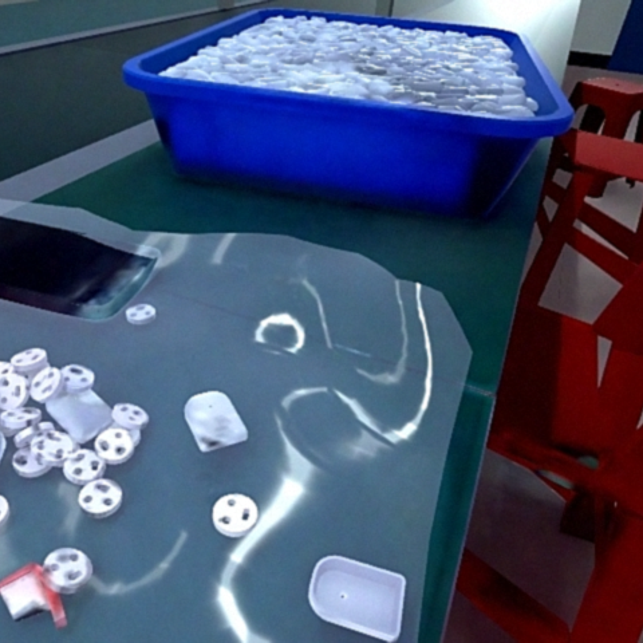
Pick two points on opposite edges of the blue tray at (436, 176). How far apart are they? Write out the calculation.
Real span: about 34.1 cm
Edges: (132, 87), (567, 131)
Span in pixels = sqrt((567 - 132)^2 + (131 - 87)^2) = 437 px
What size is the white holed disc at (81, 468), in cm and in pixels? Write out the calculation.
Real span: about 1.6 cm
Edges: (70, 480), (96, 455)
Span in pixels = sqrt((96 - 70)^2 + (480 - 455)^2) = 36 px
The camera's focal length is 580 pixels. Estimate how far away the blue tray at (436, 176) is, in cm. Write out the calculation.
Depth = focal length * real span / span in pixels = 580 * 34.1 / 437 = 45.3 cm
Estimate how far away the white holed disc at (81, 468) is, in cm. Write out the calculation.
Depth = focal length * real span / span in pixels = 580 * 1.6 / 36 = 25.8 cm
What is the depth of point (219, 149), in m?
0.52
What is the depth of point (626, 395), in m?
0.99
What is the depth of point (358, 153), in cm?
48.0
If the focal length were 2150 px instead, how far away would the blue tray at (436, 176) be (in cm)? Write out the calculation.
Depth = focal length * real span / span in pixels = 2150 * 34.1 / 437 = 167.8 cm
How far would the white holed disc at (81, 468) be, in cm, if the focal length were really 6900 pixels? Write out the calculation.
Depth = focal length * real span / span in pixels = 6900 * 1.6 / 36 = 306.7 cm
